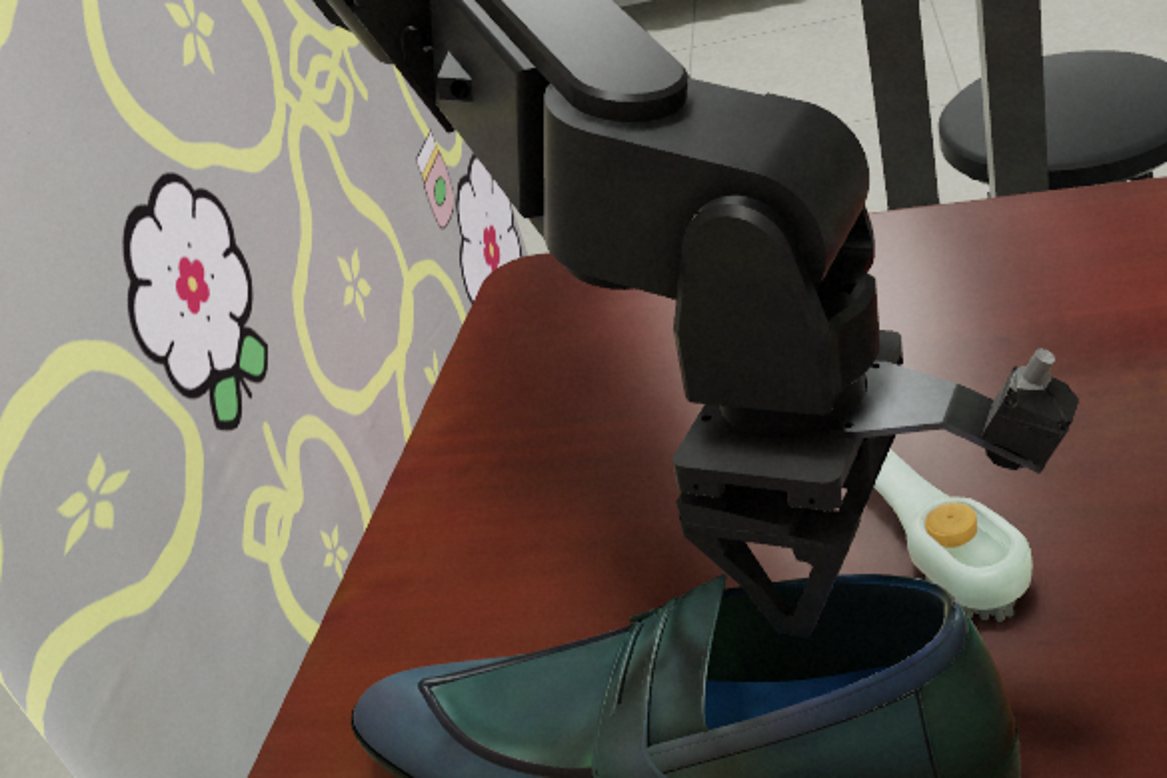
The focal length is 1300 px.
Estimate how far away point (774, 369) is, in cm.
45.6
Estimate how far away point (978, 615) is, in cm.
64.4
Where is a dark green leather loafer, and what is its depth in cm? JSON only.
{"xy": [666, 757], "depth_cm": 53.5}
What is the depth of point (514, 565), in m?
0.752
